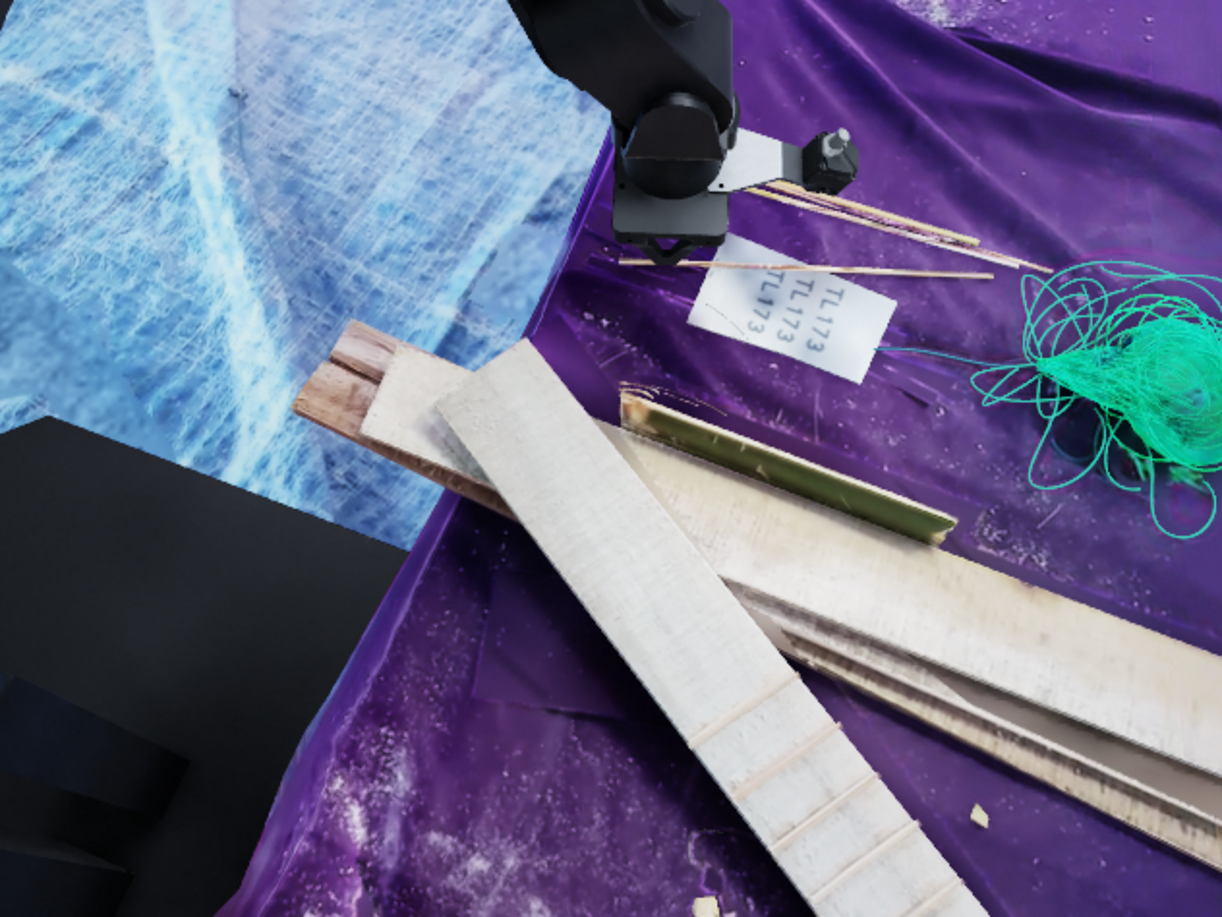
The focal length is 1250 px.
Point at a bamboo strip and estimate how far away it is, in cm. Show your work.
Position in the image: (758, 465)
Edge pixels: (620, 404), (947, 535)
Apparent size = sqrt((947 - 620)**2 + (535 - 404)**2) = 352 px
Real size ~ 20.5 cm
Depth = focal length * real size / apparent size = 1250 * 20.5 / 352 = 72.8 cm
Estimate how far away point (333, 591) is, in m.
1.11
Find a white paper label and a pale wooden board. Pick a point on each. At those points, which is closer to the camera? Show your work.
White paper label: at (838, 345), depth ~ 81.4 cm
Pale wooden board: at (586, 486), depth ~ 73.8 cm
Depths: 73.8 < 81.4
Closer: pale wooden board
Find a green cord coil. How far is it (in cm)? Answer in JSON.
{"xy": [1184, 407], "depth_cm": 75.9}
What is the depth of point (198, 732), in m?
1.06
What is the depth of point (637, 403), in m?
0.76
